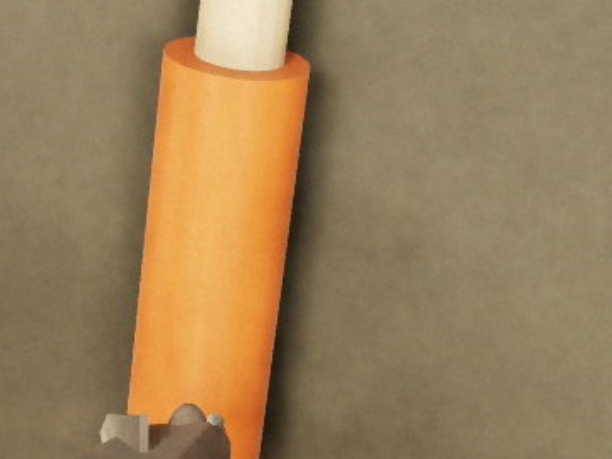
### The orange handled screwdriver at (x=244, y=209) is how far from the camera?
The distance from the camera to the orange handled screwdriver at (x=244, y=209) comes out to 0.265 m.

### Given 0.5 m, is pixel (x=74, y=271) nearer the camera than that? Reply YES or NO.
YES.

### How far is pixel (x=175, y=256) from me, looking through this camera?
Relative to the camera, pixel (x=175, y=256) sits at a depth of 0.268 m.

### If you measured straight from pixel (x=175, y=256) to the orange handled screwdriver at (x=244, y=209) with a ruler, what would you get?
Pixel (x=175, y=256) and the orange handled screwdriver at (x=244, y=209) sit about 0.012 m from each other.

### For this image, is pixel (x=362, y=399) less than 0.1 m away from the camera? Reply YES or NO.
NO.

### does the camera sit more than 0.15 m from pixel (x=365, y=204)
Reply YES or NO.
YES.

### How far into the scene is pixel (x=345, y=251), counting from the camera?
Judging by eye, pixel (x=345, y=251) is 0.286 m from the camera.

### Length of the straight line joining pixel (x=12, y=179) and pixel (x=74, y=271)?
The distance of pixel (x=12, y=179) from pixel (x=74, y=271) is about 0.016 m.

